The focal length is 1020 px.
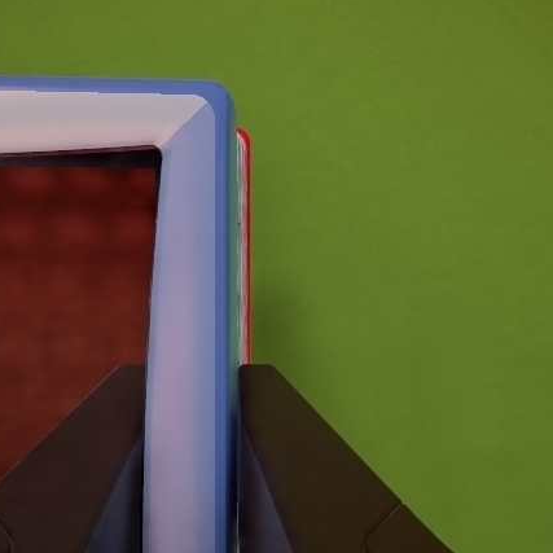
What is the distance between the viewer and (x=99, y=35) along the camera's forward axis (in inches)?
12.59

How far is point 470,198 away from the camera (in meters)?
0.300

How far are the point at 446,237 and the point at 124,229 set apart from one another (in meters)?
0.101

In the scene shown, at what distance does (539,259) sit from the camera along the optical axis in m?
0.295

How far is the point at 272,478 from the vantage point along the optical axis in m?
0.088

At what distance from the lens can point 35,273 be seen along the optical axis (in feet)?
0.784

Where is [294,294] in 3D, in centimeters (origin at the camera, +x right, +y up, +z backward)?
(0.5, -0.5, -29.5)

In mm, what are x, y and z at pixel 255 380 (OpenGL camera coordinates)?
(-2, -11, -110)

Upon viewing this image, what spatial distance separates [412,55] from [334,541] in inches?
9.94

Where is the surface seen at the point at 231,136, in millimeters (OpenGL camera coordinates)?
(-5, 14, -101)

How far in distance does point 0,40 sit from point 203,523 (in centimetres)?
25.9

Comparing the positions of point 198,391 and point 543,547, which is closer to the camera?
point 198,391

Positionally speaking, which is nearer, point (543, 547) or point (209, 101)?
point (209, 101)

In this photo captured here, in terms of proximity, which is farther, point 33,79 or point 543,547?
point 543,547

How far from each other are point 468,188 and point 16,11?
0.151 meters

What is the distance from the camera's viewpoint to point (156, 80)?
0.101 metres

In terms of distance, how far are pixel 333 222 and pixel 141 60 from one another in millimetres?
79

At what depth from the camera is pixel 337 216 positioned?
0.987 feet

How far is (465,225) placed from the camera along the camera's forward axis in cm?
29.8

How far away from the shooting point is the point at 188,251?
0.098 metres

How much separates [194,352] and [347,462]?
18 millimetres
